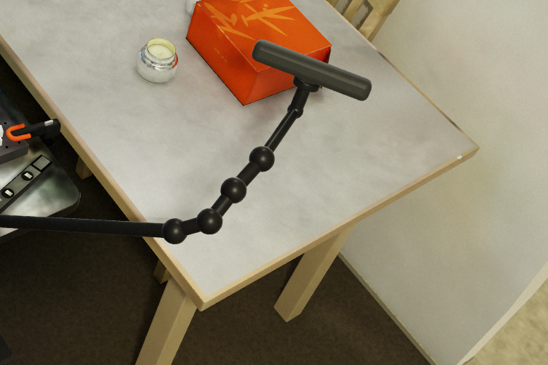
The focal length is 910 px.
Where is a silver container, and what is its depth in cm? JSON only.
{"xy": [157, 54], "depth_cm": 180.2}
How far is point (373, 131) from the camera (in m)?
1.863
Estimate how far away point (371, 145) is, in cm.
183.5
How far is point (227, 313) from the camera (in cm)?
240.0
